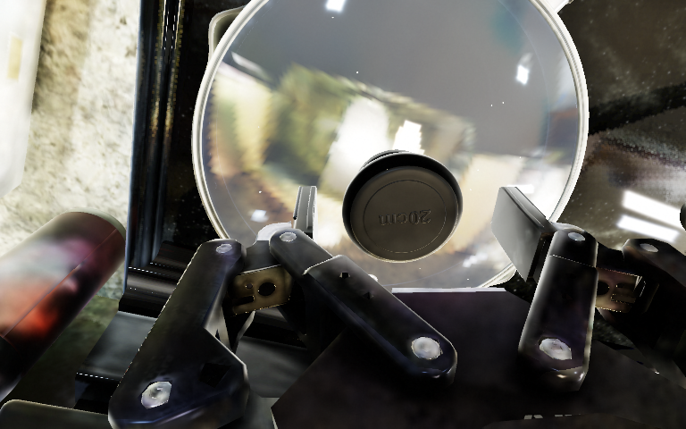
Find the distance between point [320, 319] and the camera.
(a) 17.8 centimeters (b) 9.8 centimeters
(b)
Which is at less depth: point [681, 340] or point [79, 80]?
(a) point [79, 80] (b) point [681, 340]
(b)
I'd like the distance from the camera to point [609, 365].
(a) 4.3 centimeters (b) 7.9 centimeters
(b)
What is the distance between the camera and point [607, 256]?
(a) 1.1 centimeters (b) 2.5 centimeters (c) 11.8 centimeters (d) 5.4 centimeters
(c)
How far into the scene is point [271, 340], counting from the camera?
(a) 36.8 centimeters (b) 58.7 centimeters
(a)
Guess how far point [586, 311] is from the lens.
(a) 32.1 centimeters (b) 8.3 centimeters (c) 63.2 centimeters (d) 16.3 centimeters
(b)
